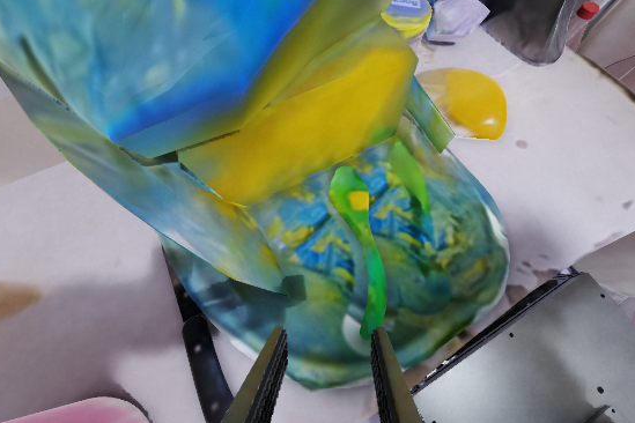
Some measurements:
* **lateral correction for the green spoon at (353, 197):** Right
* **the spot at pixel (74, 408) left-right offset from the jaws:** Left: 19 centimetres
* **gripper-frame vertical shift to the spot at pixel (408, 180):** Up: 9 centimetres
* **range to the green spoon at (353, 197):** 27 centimetres
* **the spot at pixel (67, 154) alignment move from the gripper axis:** Left: 15 centimetres / up: 11 centimetres
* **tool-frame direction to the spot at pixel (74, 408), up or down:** Down
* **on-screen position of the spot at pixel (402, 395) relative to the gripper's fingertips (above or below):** Below
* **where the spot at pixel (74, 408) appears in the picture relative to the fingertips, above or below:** Below
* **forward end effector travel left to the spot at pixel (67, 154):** 1 centimetre
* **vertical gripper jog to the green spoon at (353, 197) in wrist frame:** Up: 7 centimetres
